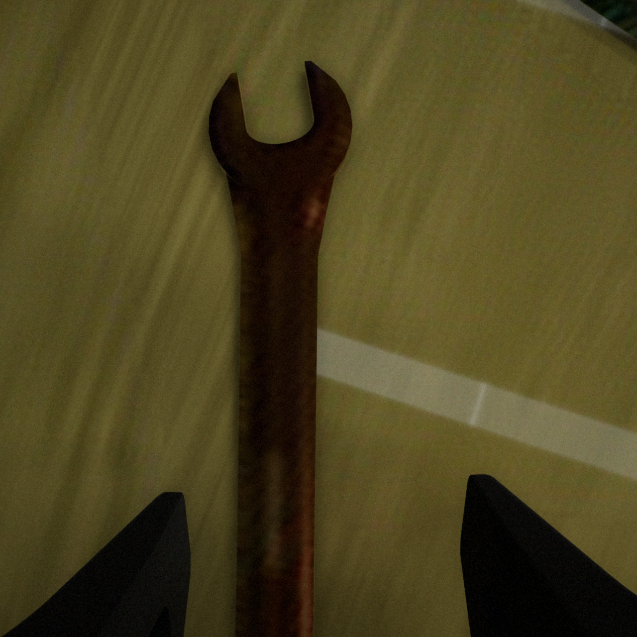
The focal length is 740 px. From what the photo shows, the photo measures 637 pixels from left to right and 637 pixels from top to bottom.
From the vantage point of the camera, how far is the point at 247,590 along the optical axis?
0.133 m

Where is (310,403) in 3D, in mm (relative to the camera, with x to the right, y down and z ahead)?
(-1, 16, 136)

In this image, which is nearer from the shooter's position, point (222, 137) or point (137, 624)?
point (137, 624)

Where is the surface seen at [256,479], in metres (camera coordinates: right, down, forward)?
(-0.011, 0.029, 0.135)

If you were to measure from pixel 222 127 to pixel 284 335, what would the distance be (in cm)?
4.1

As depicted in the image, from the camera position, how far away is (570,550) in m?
0.075

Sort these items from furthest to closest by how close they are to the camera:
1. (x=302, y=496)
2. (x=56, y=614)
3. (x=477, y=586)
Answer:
1. (x=302, y=496)
2. (x=477, y=586)
3. (x=56, y=614)

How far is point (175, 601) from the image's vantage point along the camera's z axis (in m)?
0.095

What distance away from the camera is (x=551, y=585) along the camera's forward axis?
0.221 feet

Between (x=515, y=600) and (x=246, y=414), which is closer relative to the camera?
(x=515, y=600)

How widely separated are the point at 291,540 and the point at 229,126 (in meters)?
0.077

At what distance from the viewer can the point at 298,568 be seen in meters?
0.133

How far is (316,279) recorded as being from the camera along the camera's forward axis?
5.47 inches

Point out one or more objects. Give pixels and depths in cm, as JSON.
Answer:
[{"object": "reddish-brown wrench", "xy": [261, 188], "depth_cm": 13.8}]

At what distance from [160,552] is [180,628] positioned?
0.019 m

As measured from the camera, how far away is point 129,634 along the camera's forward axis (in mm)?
74

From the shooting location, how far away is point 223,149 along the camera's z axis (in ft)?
0.456
